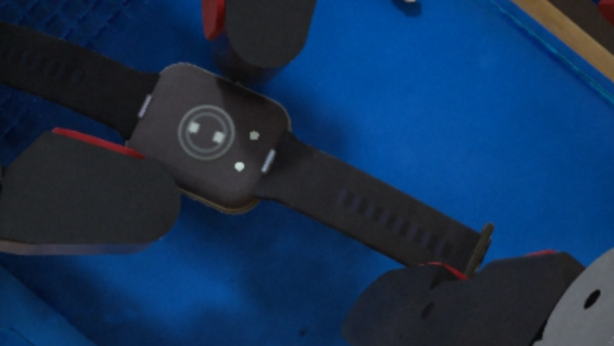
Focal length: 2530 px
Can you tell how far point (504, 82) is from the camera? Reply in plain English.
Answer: It's about 87.6 cm away.
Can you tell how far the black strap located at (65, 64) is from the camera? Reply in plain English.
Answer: It's about 80.4 cm away.
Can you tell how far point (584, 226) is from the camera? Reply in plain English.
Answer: It's about 86.3 cm away.
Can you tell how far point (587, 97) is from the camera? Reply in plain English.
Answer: It's about 87.5 cm away.
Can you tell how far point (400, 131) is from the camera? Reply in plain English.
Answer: It's about 87.2 cm away.
